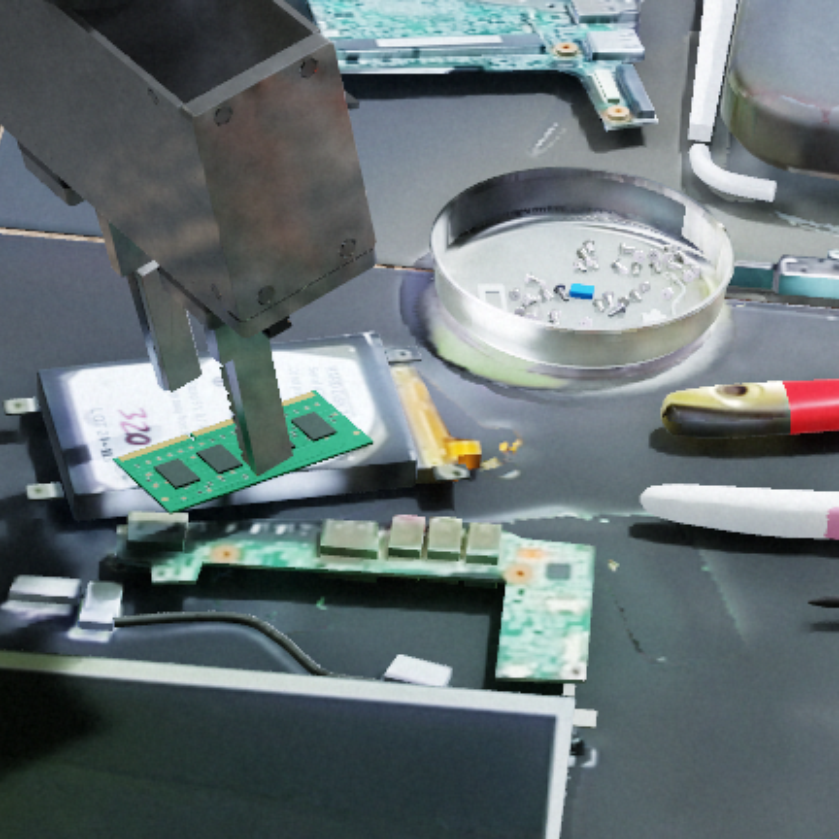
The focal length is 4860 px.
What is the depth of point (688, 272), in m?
1.464
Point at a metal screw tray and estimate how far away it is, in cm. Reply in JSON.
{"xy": [478, 220], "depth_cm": 148.1}
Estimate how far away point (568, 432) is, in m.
1.402
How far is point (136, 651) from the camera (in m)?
1.303
